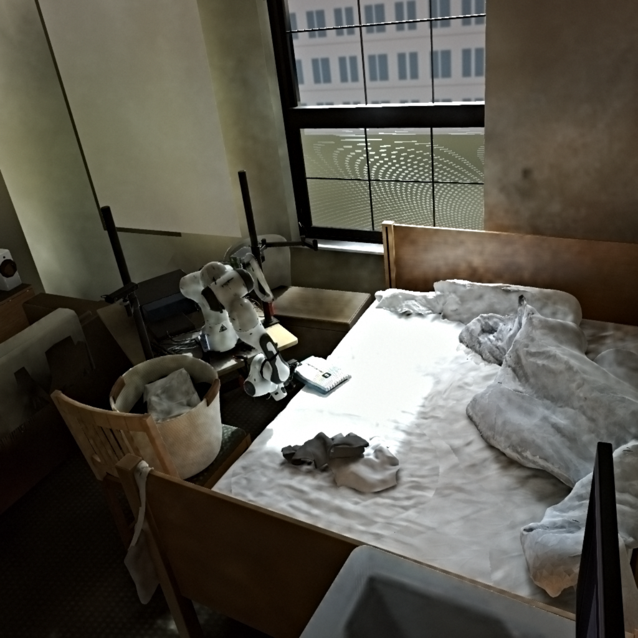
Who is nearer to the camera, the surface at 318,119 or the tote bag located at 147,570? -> tote bag located at 147,570
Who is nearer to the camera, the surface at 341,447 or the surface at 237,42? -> surface at 341,447
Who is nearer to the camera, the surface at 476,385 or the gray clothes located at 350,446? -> gray clothes located at 350,446
